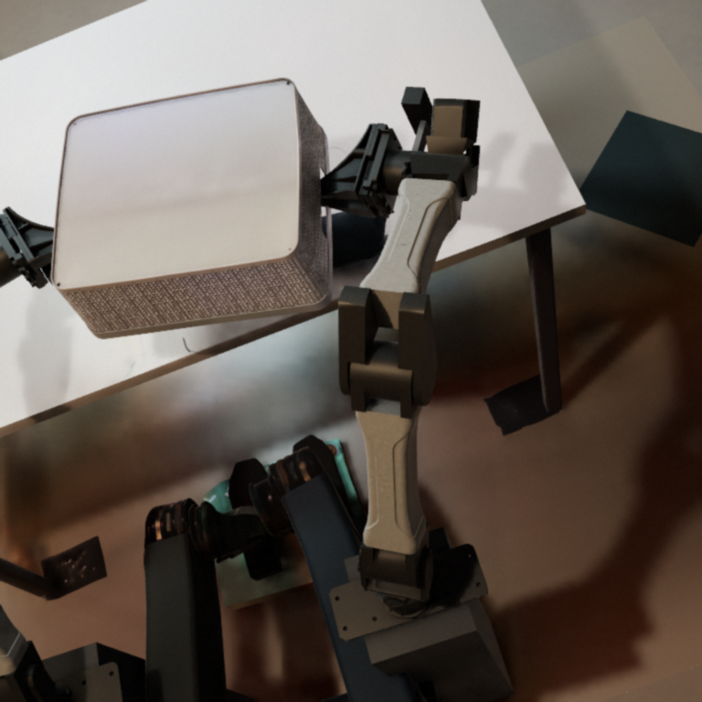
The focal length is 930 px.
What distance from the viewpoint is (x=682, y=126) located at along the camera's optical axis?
7.361ft

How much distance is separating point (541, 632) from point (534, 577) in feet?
0.35

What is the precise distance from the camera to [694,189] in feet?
7.08

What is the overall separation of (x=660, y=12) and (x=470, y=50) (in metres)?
1.16

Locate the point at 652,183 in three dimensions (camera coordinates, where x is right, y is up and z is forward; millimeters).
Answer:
(709, 395, 2191)

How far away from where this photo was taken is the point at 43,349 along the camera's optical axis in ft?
4.69

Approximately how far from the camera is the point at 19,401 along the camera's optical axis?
1.40m

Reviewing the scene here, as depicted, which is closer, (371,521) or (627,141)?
(371,521)

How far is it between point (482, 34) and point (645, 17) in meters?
1.11

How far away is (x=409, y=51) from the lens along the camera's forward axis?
152.9cm

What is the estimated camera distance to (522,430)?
2.00 meters

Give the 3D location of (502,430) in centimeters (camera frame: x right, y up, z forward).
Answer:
(32.6, -17.2, 200.6)

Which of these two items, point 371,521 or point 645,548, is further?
point 645,548

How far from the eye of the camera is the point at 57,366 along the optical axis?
55.47 inches

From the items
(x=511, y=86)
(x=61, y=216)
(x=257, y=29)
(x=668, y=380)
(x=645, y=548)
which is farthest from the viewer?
(x=668, y=380)

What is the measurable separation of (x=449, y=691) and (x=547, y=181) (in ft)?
2.75

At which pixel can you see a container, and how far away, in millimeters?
[111,227], 1148 millimeters

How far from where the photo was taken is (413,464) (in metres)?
1.04
